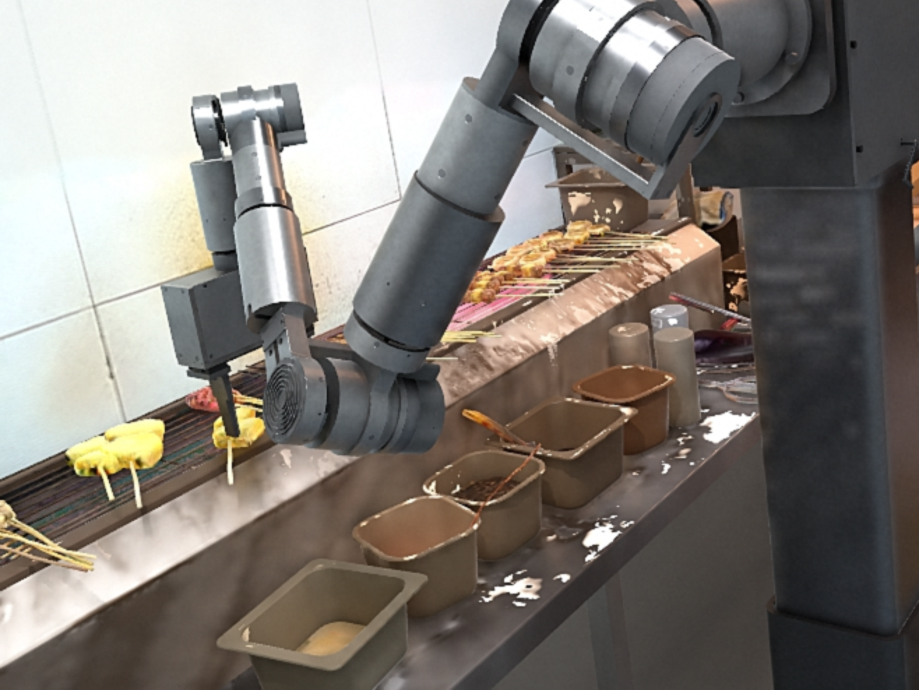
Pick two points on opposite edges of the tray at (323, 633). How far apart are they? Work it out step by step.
Actual size ≈ 17.8 cm
Edge pixels: (236, 624), (407, 624)
Size in the image = 407 - 236 = 171 px
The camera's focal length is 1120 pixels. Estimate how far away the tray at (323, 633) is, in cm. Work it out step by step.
Depth = focal length × actual size / size in the image = 1120 × 17.8 / 171 = 116.6 cm
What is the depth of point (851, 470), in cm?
117.8
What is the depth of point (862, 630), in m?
1.230
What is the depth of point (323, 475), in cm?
130.5
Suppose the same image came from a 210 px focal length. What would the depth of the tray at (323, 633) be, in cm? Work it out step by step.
Depth = focal length × actual size / size in the image = 210 × 17.8 / 171 = 21.9 cm
